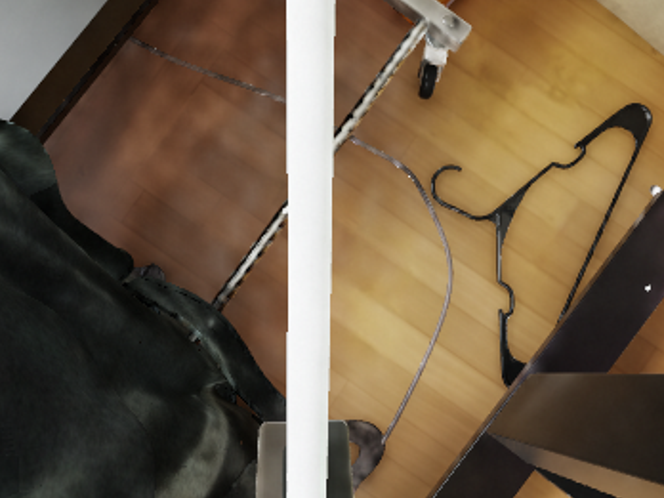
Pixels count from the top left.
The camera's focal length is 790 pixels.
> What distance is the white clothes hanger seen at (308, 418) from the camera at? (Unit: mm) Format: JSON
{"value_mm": 112}
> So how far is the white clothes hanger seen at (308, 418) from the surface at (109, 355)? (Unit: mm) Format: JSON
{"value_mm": 607}
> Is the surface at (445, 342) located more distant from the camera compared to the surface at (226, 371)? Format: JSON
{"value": true}
